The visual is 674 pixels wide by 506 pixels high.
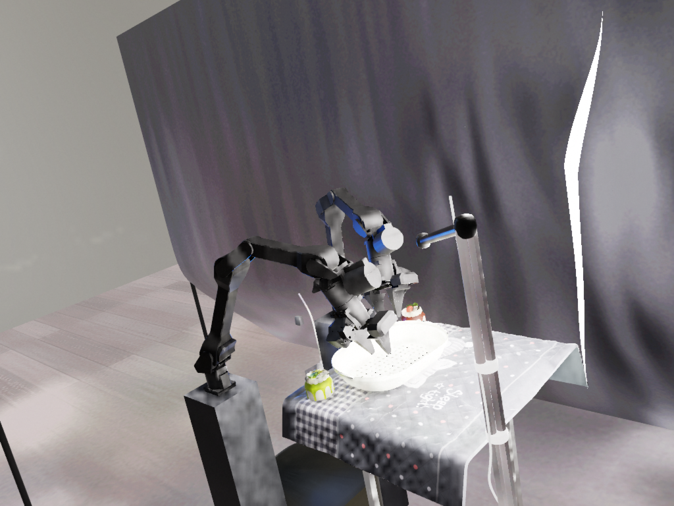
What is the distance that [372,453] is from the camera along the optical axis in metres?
1.24

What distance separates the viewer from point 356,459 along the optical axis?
50.23 inches

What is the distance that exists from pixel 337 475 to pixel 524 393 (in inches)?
36.11

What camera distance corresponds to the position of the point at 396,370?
1451 millimetres

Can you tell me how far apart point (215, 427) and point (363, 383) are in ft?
1.39

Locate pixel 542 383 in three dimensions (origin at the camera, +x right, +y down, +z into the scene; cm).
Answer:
(44.7, 28.3, 129.8)

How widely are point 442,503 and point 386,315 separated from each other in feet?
1.23

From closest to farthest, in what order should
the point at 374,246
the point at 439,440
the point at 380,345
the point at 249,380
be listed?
the point at 439,440
the point at 380,345
the point at 374,246
the point at 249,380

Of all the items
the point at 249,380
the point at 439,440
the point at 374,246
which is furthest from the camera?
the point at 249,380

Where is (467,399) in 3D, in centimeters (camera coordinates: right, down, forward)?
(28.2, 31.7, 128.7)

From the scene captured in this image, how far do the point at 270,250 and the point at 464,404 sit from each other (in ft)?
1.75

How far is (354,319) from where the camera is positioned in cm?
127.2

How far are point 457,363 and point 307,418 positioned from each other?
386mm

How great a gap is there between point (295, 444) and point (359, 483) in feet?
1.19

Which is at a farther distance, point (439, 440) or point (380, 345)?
point (380, 345)

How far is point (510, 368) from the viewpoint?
4.529ft

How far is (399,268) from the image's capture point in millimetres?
1525

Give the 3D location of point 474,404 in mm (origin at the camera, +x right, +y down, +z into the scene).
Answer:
(292, 321, 1265)

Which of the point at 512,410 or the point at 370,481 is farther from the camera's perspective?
the point at 370,481

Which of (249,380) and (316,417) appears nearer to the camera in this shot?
(316,417)

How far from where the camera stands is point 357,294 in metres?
1.25

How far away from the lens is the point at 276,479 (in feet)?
5.39

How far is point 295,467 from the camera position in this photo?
2057 millimetres
